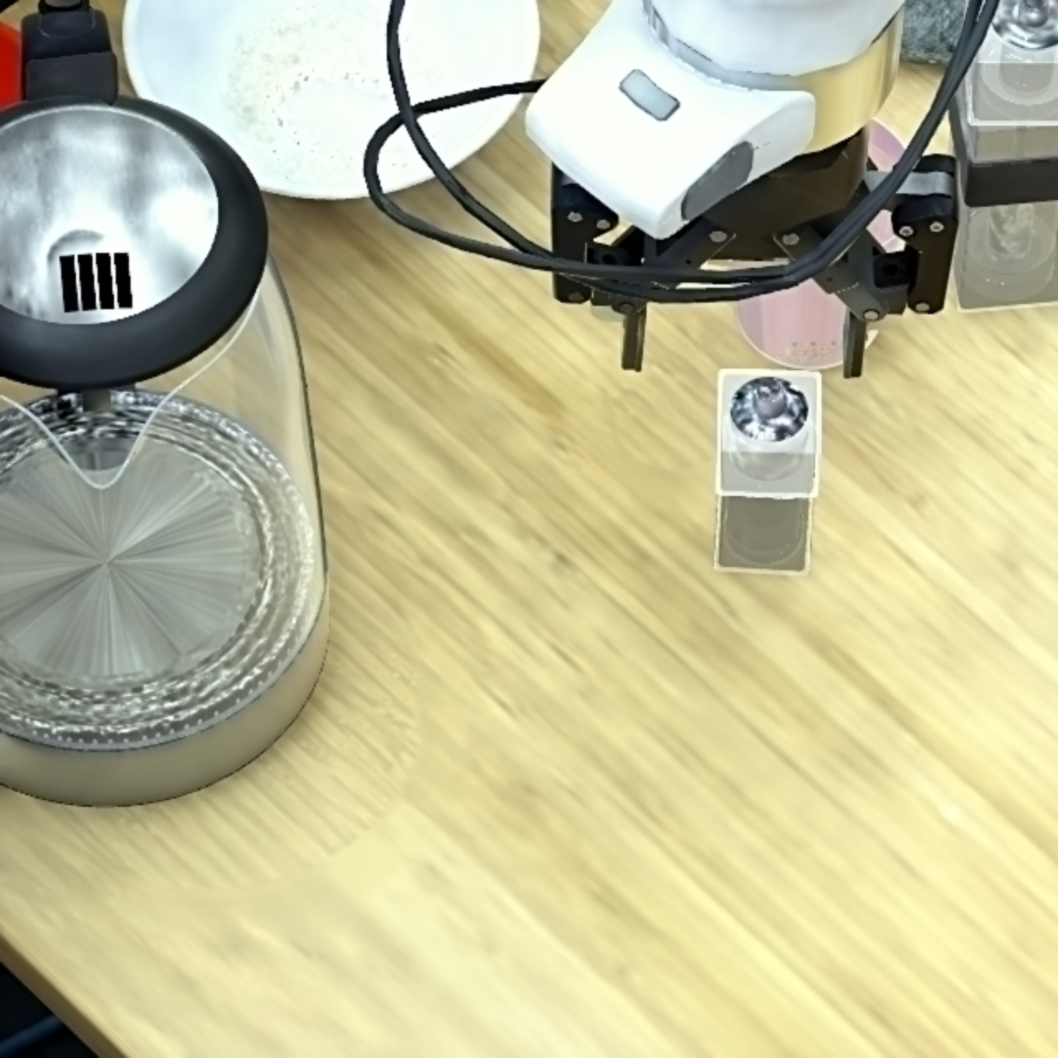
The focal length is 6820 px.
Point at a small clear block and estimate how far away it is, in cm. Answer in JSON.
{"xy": [764, 528], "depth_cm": 248.7}
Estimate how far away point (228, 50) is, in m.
2.62
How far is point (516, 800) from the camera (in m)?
2.45
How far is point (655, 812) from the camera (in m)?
2.45
